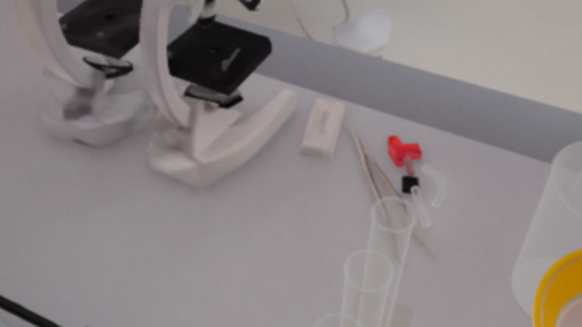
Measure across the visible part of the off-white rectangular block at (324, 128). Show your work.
True size ~ 3.5 cm
Endpoints: (306, 124), (338, 132)
Apparent size = sqrt((338 - 306)**2 + (132 - 124)**2) = 33 px
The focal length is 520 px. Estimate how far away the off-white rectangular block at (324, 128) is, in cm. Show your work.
Distance from the camera = focal length * true size / apparent size = 520 * 3.5 / 33 = 55.2 cm
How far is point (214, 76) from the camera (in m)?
0.471
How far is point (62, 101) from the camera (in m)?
0.540
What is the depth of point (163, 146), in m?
0.504
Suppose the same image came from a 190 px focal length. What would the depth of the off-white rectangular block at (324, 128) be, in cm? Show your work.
Distance from the camera = focal length * true size / apparent size = 190 * 3.5 / 33 = 20.2 cm
